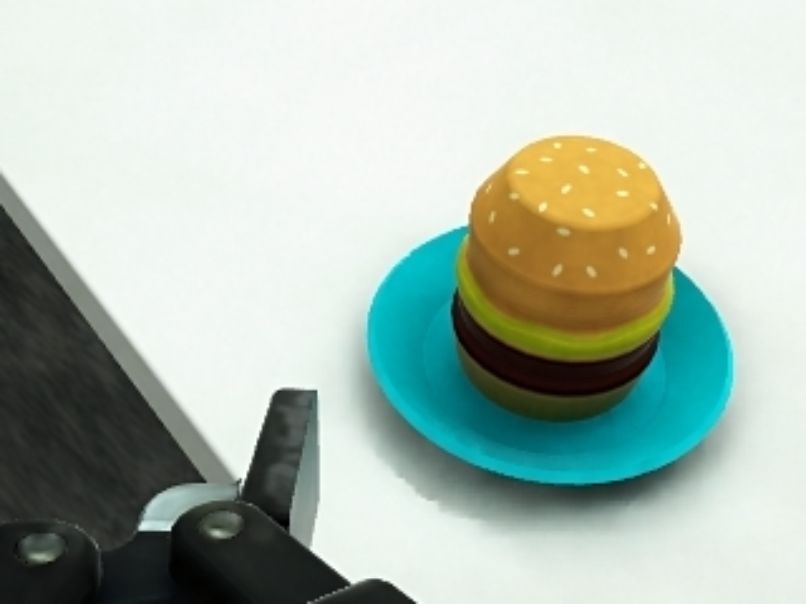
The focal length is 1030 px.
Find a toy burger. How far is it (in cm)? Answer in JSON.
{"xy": [600, 230], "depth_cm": 22.1}
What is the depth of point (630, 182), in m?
0.230
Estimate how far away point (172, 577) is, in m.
0.113
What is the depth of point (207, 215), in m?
0.317
